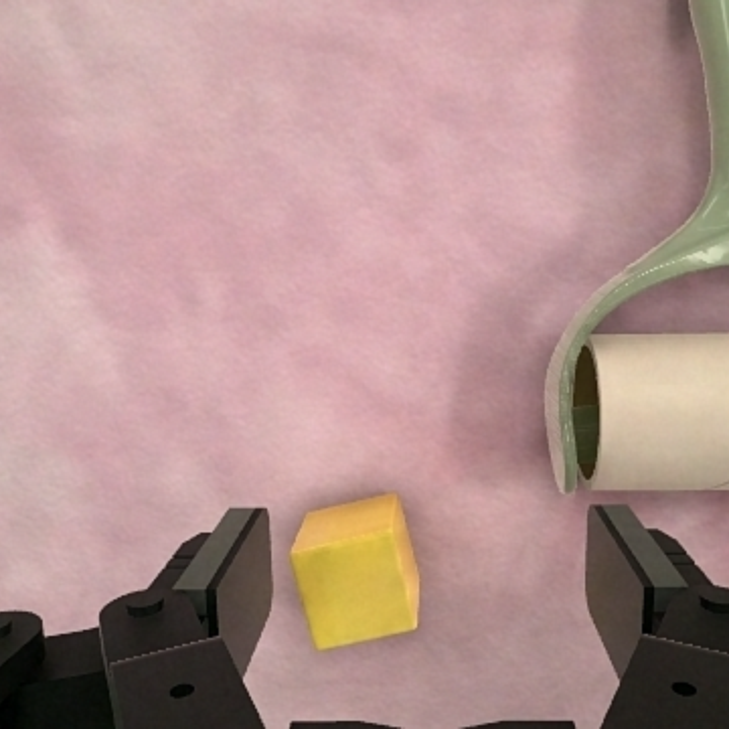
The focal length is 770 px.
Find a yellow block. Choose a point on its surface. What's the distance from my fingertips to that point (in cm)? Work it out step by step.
Where the fingertips would meet: pixel (428, 555), depth ≈ 15.1 cm
Yellow block: pixel (355, 584), depth ≈ 22.3 cm
Forward = object depth - fingertip depth = 22.3 - 15.1 = 7.2 cm
Right of the fingertips ≈ -2.0 cm
Down from the fingertips ≈ 2.6 cm
Straight-line distance = √(forward² + right² + down²) = √(7.2² + (-2.0)² + 2.6²) = 7.9 cm
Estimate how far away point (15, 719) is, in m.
0.10
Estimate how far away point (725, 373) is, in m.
0.20
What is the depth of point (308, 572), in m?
0.22
